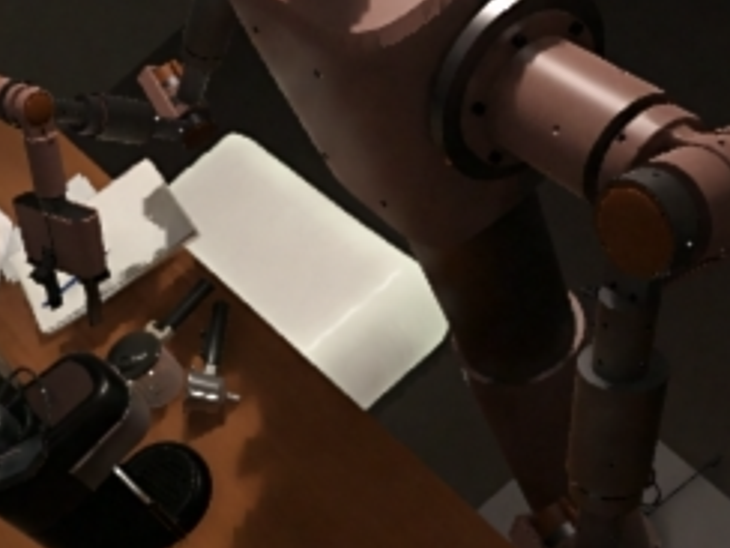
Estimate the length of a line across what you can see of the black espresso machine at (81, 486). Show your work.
True span ≈ 20.5 cm
Edges: (30, 538), (149, 419)
Span in the image = √((149 - 30)² + (538 - 419)²) = 168 px
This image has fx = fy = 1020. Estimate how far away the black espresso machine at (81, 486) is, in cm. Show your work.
Depth = focal length × true span / span in the image = 1020 × 20.5 / 168 = 124.5 cm
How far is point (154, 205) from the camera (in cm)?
171.9
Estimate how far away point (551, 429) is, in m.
1.440
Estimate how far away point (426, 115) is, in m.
0.861
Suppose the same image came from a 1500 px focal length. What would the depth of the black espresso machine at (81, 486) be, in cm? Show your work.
Depth = focal length × true span / span in the image = 1500 × 20.5 / 168 = 183.0 cm
